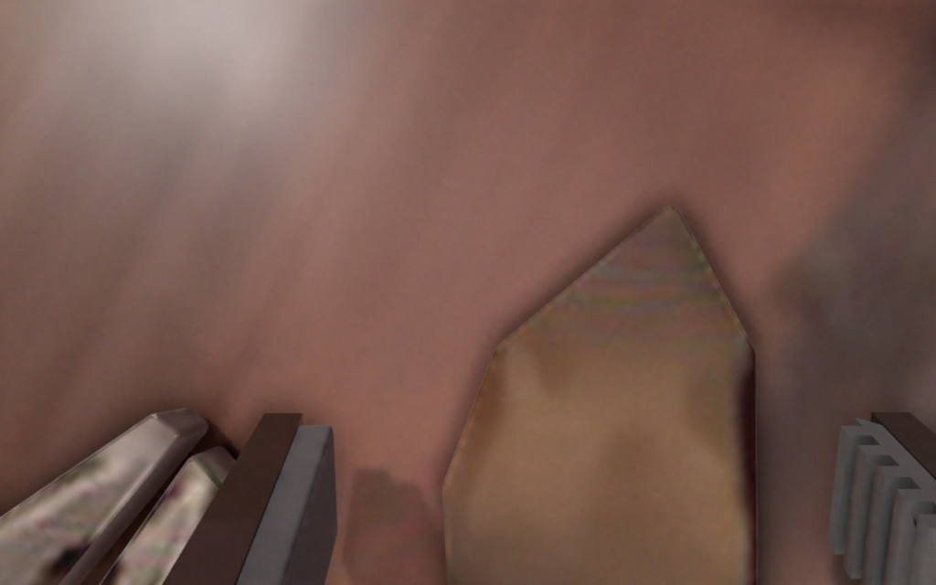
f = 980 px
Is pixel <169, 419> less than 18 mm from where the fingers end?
no

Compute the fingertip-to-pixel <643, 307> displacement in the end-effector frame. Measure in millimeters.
right: 8 mm, up: 11 mm, forward: 19 mm

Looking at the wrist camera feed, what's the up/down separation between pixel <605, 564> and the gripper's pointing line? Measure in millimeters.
down: 15 mm

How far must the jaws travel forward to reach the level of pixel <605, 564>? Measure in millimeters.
9 mm

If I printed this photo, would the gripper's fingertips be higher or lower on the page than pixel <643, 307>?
lower

